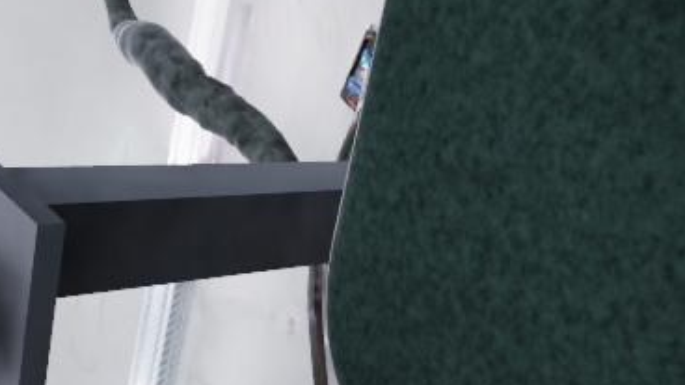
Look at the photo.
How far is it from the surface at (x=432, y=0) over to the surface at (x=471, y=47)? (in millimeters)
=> approximately 33 mm
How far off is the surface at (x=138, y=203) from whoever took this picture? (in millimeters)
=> approximately 511 mm
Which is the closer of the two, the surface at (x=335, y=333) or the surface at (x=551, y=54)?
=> the surface at (x=551, y=54)
